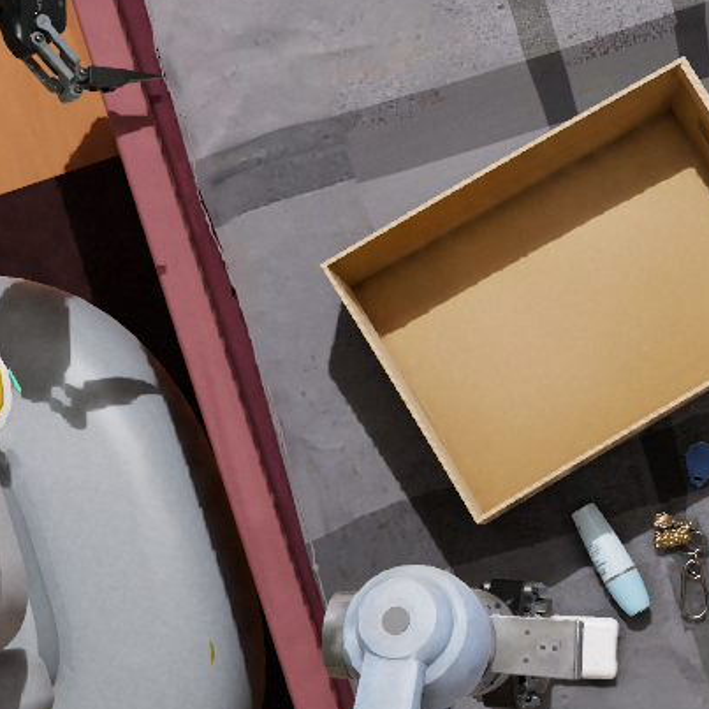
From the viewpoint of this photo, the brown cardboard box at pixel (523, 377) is 2.0 m away.
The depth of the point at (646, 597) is 2.0 m.
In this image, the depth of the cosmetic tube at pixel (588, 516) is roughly 2.0 m.
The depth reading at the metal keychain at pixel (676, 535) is 2.0 m.
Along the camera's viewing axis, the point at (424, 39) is 2.0 m out.
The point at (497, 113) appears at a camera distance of 2.0 m.
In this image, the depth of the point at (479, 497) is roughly 2.0 m.
